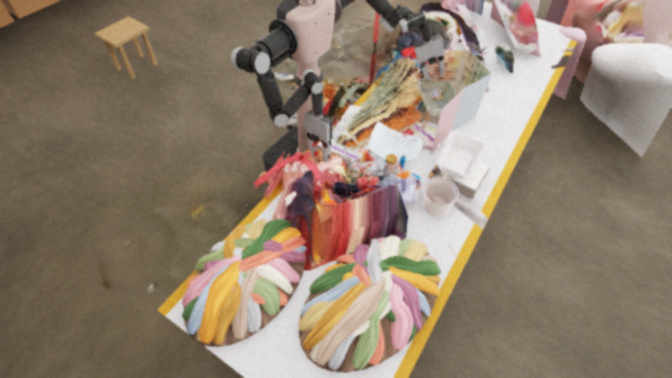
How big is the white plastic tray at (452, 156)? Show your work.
Physical size ≈ 20.1 cm
Edge pixels: (441, 147), (478, 163)
Apparent size = √((478 − 441)² + (163 − 147)²) = 40 px
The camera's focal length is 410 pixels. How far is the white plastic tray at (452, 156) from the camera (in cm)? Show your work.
Distance from the camera = focal length × physical size / apparent size = 410 × 20.1 / 40 = 206.0 cm
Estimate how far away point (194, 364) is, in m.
2.141
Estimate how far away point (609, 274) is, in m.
2.524
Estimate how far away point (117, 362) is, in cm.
213.4
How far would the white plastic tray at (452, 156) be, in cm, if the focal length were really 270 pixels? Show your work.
Distance from the camera = focal length × physical size / apparent size = 270 × 20.1 / 40 = 135.7 cm
